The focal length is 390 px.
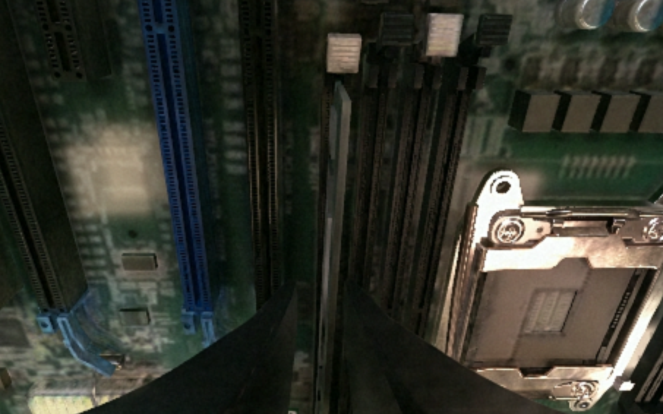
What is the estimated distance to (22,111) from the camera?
3.65 inches

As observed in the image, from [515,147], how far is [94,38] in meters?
0.110

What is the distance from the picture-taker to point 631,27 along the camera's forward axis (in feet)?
0.307

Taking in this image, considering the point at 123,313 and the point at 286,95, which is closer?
the point at 286,95

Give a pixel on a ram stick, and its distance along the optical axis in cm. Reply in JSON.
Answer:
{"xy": [337, 208], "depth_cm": 7.7}

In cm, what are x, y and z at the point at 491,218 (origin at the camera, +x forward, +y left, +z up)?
(11.9, -4.8, -0.4)

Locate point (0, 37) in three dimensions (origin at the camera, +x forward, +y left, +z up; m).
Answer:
(0.086, 0.074, 0.038)

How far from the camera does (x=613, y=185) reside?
12.1 cm

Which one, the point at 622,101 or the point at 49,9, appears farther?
the point at 622,101

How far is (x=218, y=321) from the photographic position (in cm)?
13.1

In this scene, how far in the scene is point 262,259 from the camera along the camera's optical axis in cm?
10.6

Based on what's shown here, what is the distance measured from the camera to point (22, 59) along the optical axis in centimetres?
9.3

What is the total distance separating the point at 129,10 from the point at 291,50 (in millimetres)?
38

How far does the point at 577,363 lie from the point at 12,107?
0.637ft

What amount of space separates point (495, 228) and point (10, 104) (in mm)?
130

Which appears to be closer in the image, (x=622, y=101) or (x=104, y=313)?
(x=622, y=101)

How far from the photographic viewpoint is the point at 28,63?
9.4cm

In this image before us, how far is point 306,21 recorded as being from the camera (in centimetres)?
9.4
